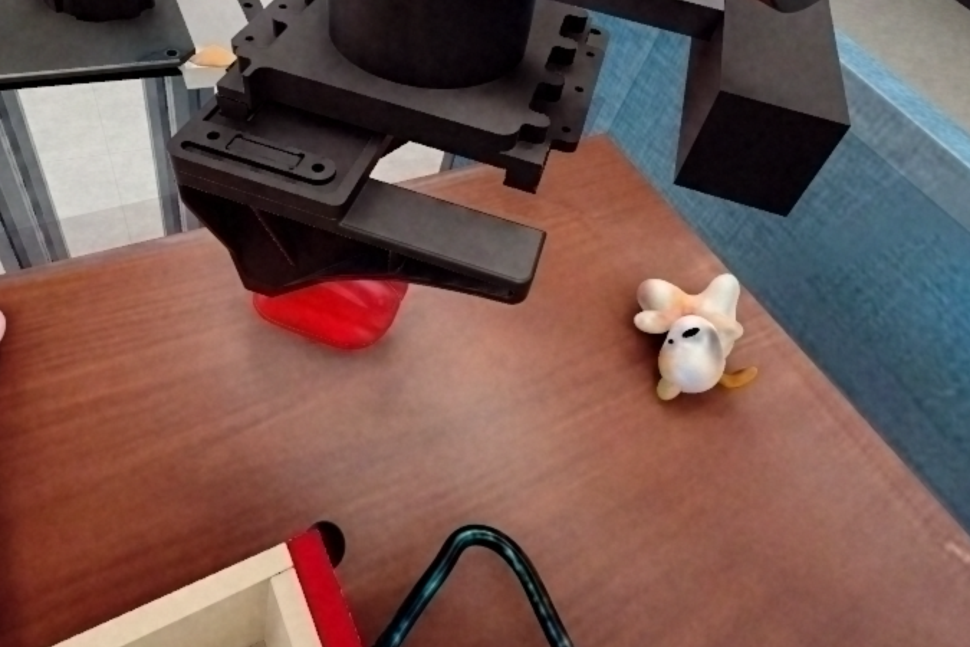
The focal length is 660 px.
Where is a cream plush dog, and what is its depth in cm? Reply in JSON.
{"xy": [689, 322], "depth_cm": 31.4}
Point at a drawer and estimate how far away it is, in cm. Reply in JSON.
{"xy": [301, 616], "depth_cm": 15.3}
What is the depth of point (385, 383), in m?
0.292
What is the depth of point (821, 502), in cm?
30.4
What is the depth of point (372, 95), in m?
0.166
